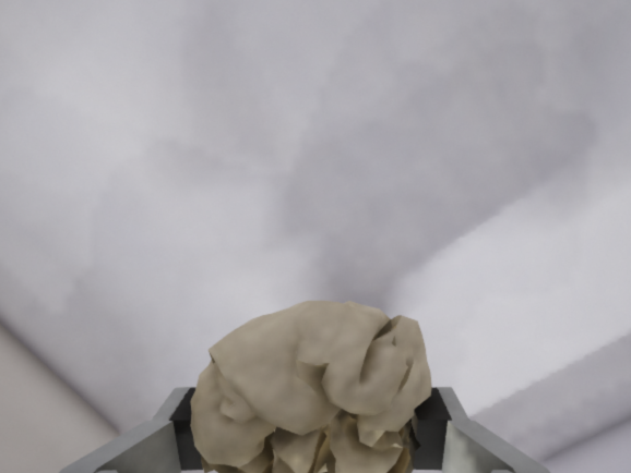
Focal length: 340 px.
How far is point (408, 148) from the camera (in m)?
0.144
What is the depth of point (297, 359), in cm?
8.1
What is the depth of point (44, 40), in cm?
13.4
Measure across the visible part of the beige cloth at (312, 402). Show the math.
Real span ≈ 6.1 cm
Edges: (191, 402), (422, 402)
Span in the image = 422 − 191 = 231 px
